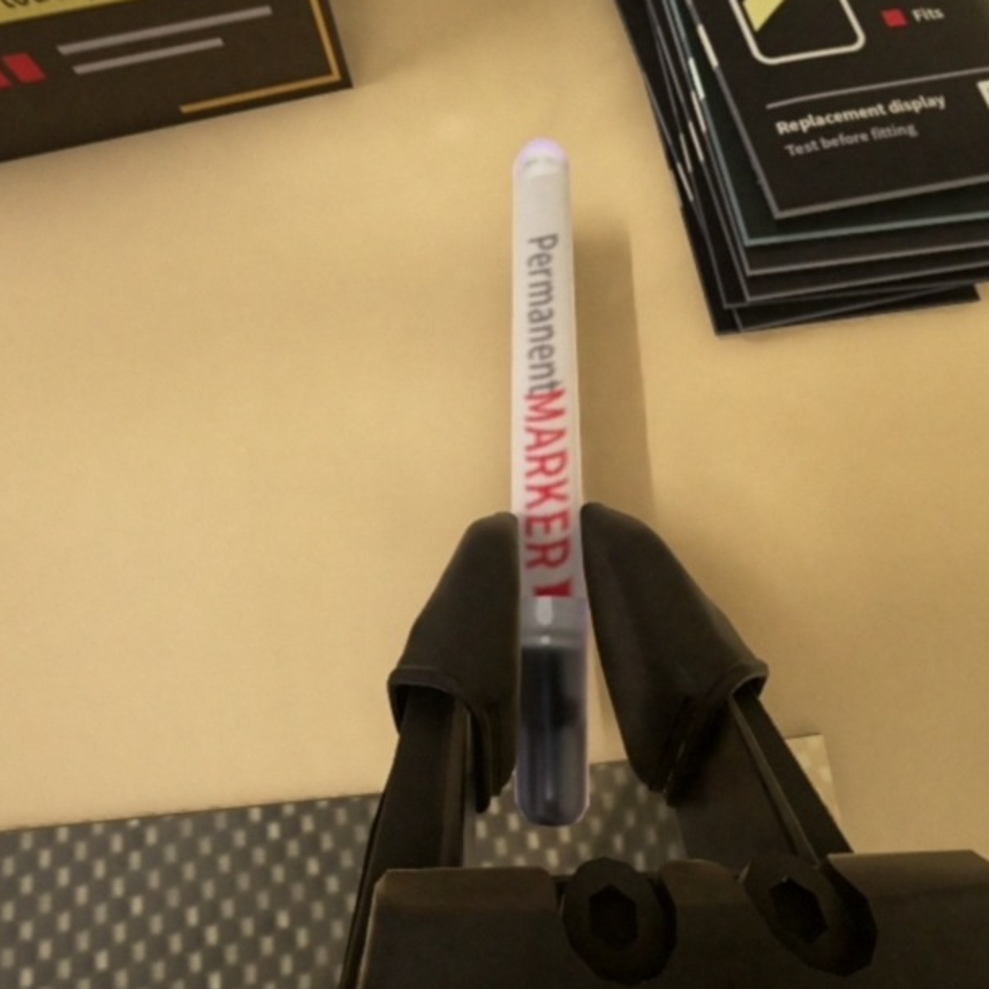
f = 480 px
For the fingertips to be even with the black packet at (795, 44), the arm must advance 82mm.
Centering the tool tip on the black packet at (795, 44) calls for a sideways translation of 68mm right.
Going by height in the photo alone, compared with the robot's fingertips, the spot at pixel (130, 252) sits higher.
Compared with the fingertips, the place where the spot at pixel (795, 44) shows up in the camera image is higher.
